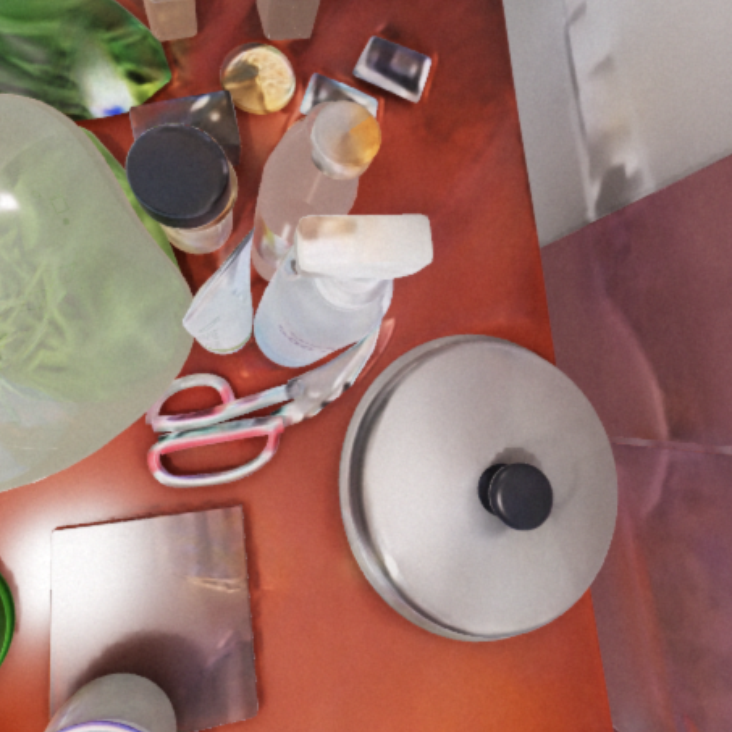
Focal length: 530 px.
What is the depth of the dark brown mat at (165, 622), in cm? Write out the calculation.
True size ≈ 13.7 cm
Edge pixels: (50, 631), (250, 616)
Size in pixels = √((250 − 50)² + (631 − 616)²) = 201 px
Distance from the camera = focal length × true size ÷ size in pixels = 530 × 13.7 ÷ 201 = 36.1 cm
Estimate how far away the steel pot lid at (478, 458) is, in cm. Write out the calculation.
True size ≈ 24.0 cm
Edge pixels: (478, 334), (478, 641)
Size in pixels = 641 − 334 = 307 px
Distance from the camera = focal length × true size ÷ size in pixels = 530 × 24.0 ÷ 307 = 41.4 cm
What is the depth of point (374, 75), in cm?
48.7
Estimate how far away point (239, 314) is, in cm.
32.5
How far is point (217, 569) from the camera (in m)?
0.396
